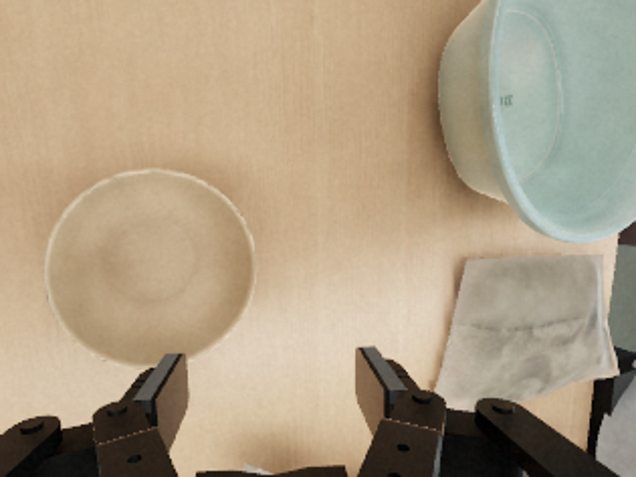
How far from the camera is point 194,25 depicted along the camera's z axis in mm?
231

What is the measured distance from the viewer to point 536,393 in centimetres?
39.2

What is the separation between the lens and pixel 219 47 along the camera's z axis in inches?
9.41

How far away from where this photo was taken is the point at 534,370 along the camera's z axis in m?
0.377

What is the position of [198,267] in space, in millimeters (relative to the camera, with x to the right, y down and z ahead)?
(-75, 19, 235)

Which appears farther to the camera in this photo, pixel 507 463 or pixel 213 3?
pixel 213 3

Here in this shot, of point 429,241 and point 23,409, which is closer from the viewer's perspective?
point 23,409

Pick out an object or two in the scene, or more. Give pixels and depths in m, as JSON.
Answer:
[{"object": "basin", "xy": [552, 142], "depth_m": 0.389}, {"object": "grey plastic bag", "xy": [525, 354], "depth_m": 0.370}, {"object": "beige bowl", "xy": [146, 255], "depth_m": 0.223}]

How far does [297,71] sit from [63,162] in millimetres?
155

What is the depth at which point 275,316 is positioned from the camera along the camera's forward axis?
274 millimetres

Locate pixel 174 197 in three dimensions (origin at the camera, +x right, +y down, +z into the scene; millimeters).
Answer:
(-81, -23, 215)

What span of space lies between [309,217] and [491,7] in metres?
0.159

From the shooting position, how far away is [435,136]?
0.327 metres

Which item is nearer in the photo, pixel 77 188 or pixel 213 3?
pixel 77 188

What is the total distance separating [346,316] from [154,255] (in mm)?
152

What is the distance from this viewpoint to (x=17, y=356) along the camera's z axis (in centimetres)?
20.0

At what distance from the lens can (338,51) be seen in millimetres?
278

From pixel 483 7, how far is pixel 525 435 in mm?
275
